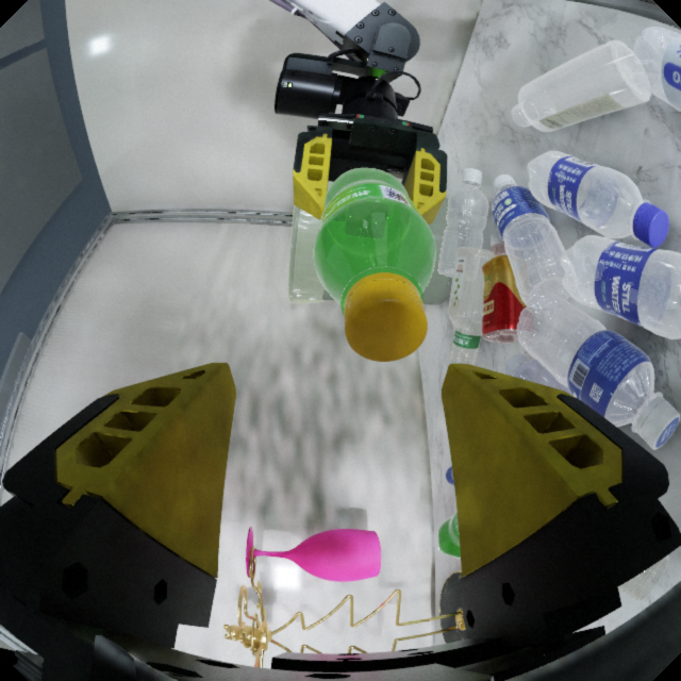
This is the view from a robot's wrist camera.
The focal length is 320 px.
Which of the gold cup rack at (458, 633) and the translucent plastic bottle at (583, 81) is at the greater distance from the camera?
the gold cup rack
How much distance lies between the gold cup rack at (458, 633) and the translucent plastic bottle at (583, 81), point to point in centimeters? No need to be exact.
65 cm
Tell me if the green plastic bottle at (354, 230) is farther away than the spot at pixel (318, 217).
no
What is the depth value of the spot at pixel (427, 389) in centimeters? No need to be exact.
62 cm
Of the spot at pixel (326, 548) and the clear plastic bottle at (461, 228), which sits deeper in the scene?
the clear plastic bottle at (461, 228)
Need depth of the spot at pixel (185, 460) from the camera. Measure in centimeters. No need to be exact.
6 cm
